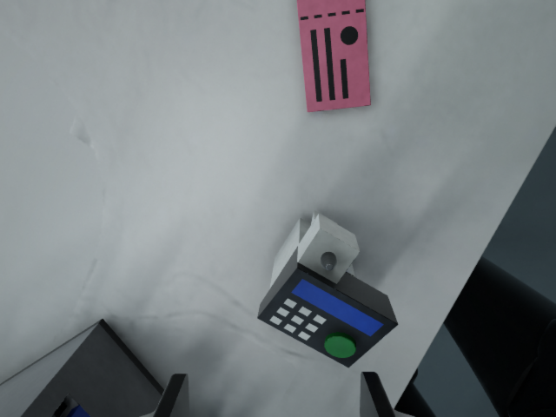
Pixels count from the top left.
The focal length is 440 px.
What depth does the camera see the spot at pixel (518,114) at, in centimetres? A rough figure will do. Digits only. 23
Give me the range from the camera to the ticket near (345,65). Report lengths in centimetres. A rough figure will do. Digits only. 23
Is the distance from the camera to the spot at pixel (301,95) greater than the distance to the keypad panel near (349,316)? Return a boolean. true
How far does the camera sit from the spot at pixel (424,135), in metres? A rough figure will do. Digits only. 0.24
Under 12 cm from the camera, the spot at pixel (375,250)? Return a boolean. false
